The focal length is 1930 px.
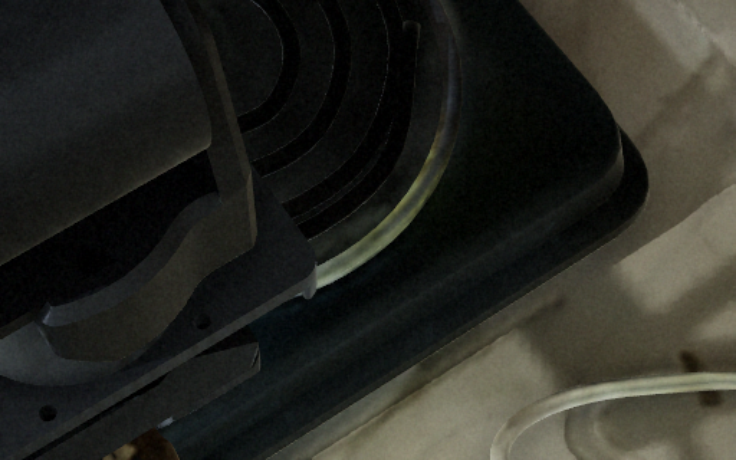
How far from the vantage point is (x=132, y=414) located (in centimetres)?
44.9

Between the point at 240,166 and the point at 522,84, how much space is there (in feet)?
0.898

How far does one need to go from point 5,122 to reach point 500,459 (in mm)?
305

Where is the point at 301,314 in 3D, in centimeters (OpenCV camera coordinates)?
(-2.1, 2.7, 61.4)

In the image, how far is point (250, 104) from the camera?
0.648 metres

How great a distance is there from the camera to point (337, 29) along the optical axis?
0.649 meters

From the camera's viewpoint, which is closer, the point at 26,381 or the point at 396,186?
the point at 26,381

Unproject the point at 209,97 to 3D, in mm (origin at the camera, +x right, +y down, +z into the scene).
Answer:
(-31, -26, 375)

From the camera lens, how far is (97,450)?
0.449 meters

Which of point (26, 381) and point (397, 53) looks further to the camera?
point (397, 53)

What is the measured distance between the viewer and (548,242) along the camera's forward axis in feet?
2.136

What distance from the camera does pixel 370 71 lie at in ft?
2.146

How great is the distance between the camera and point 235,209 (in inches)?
15.85

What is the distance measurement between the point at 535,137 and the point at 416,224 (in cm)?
5.2

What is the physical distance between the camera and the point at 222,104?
378 mm

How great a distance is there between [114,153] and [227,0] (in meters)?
0.318

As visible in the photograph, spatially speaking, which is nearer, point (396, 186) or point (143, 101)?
point (143, 101)
